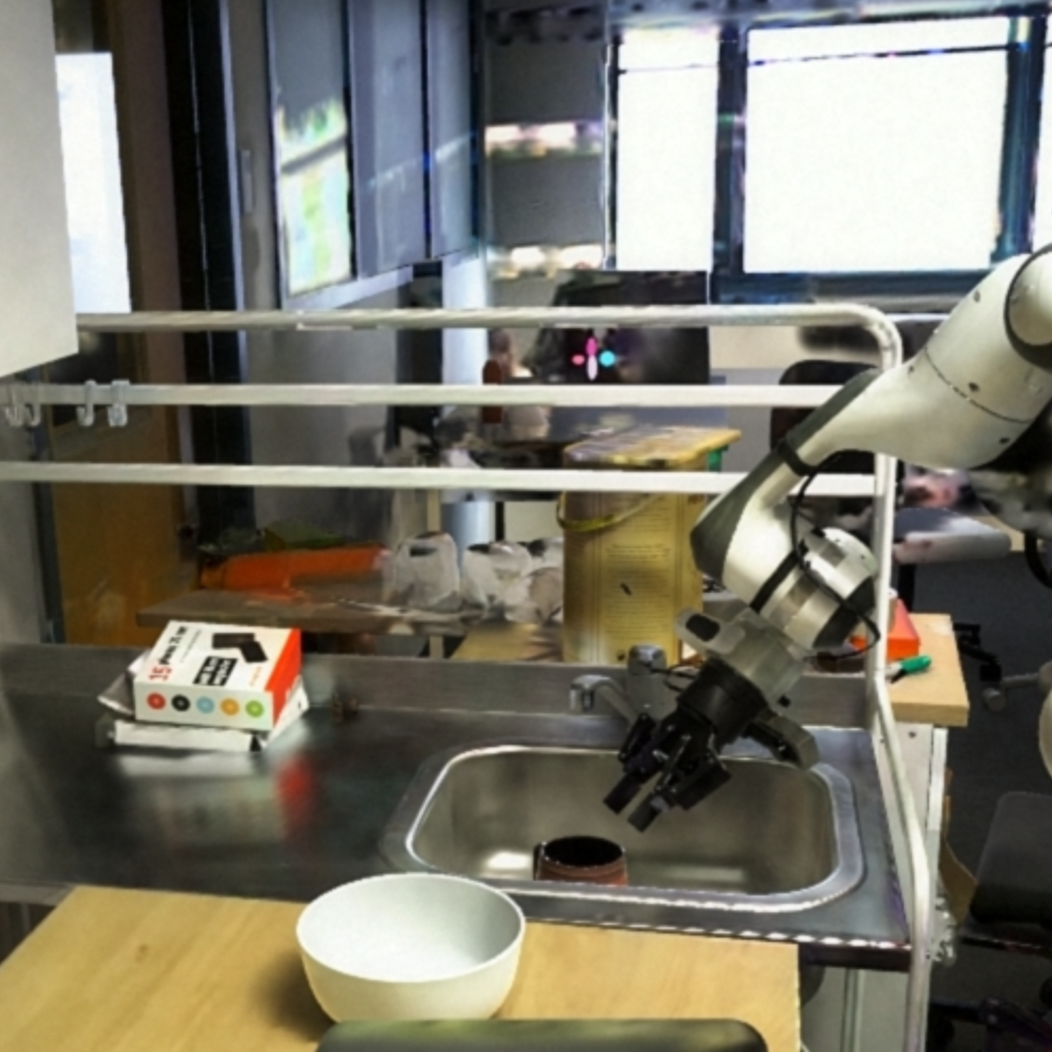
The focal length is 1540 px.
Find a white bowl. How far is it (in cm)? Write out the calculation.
Position in the image: (475, 932)
Opposite edges: (300, 949), (520, 944)
Size in pixels = sqrt((520 - 300)^2 + (949 - 944)^2) = 220 px
True size: about 16.5 cm
Distance = focal length * true size / size in pixels = 1540 * 16.5 / 220 = 115.5 cm
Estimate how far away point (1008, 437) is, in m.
1.282
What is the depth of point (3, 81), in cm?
137.6
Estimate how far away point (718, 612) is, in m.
2.124
